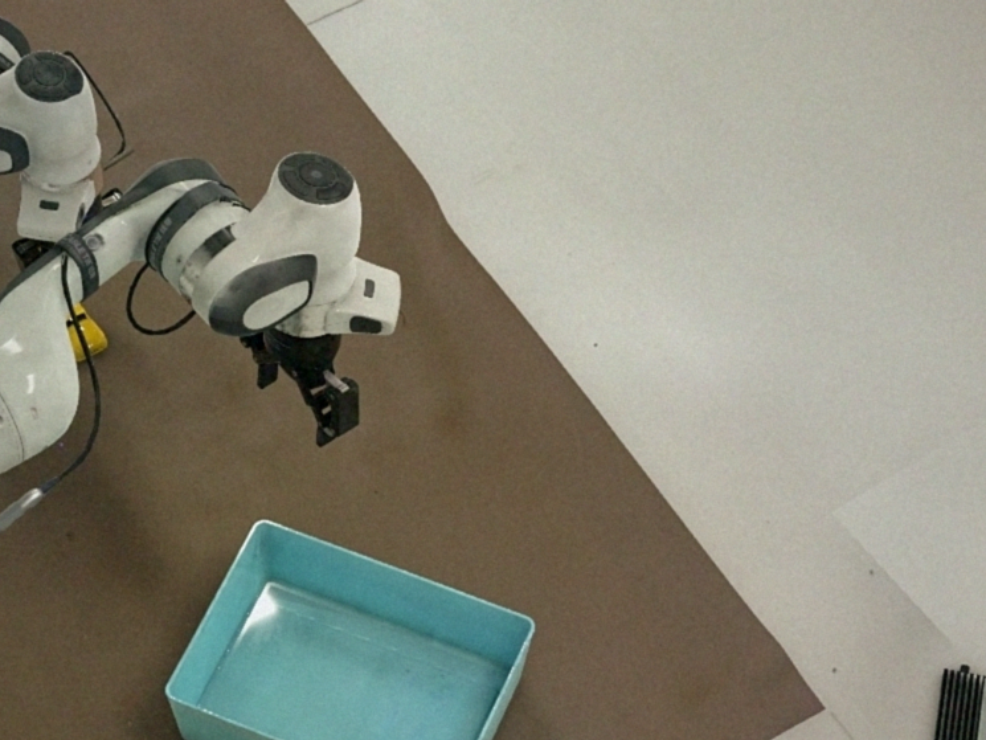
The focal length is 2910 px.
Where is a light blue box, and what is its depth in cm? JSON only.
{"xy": [403, 727], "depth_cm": 305.9}
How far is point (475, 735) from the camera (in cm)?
305.4
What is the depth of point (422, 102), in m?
3.55
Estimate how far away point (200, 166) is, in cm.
262.8
